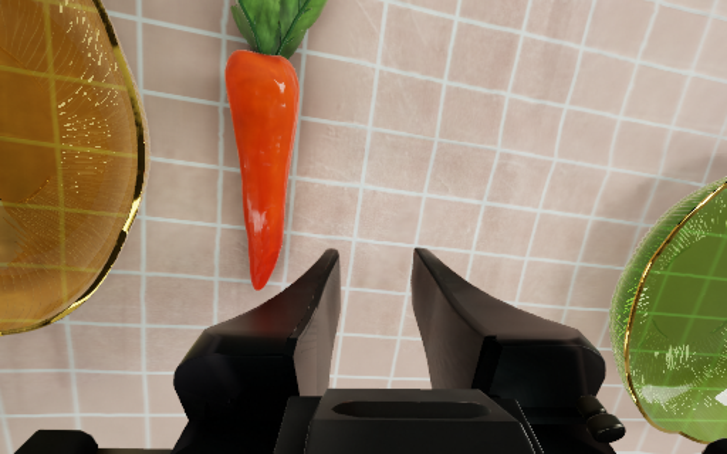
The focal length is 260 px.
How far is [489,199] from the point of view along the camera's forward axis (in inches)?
7.95

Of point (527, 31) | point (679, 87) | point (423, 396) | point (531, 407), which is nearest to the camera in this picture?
point (423, 396)

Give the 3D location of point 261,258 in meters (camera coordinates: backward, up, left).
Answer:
(-0.170, -0.021, 0.065)

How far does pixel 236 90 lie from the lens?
0.134 metres

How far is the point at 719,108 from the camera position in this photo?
0.209 m

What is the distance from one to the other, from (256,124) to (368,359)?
0.193 metres

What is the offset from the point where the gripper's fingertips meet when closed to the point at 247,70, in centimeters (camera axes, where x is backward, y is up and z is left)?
(-0.9, 9.6, 6.4)

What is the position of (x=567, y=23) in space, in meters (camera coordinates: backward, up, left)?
(-0.182, 0.140, -0.140)

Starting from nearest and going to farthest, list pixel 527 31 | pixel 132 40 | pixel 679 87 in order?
pixel 132 40 → pixel 527 31 → pixel 679 87

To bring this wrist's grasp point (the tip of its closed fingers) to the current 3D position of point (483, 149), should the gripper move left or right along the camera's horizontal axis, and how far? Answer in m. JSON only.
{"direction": "right", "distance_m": 0.080}

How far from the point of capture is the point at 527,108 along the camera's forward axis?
192mm

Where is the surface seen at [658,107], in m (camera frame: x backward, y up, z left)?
(-0.204, 0.092, -0.227)

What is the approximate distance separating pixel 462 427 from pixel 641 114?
29.1 cm

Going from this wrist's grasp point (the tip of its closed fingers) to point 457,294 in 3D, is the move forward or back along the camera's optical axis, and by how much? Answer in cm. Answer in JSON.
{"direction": "back", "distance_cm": 4.6}

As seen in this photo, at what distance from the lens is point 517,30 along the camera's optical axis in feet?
0.589

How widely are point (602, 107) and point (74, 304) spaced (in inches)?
14.41

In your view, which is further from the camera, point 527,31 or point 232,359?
point 527,31

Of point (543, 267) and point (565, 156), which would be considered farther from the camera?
point (543, 267)

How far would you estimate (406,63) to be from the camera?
17.6cm

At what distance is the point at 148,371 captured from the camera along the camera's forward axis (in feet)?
0.648

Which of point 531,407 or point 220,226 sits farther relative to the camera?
point 220,226

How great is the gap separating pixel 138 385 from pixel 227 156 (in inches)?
7.30

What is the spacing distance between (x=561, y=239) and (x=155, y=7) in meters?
0.322

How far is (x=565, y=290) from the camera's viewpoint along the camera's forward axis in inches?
8.89

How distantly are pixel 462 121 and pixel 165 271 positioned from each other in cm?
23.4

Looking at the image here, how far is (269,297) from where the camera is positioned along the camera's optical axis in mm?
198

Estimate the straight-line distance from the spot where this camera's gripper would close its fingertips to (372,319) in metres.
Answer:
0.107
